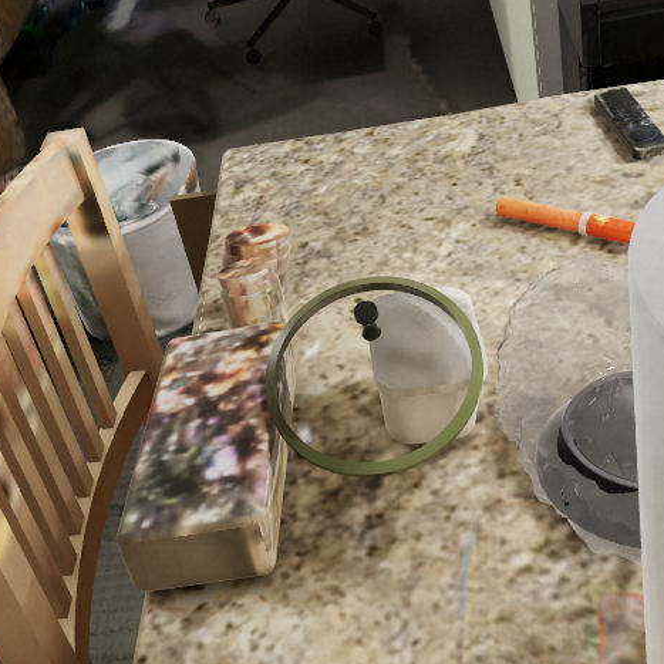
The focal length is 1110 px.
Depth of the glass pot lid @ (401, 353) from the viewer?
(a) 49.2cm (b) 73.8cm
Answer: (b)
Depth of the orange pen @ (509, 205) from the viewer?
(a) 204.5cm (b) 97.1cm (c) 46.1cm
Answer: (b)
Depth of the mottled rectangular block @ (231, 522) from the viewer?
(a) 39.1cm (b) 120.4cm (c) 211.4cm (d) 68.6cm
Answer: (d)
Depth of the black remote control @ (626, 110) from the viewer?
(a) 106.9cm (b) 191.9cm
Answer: (a)
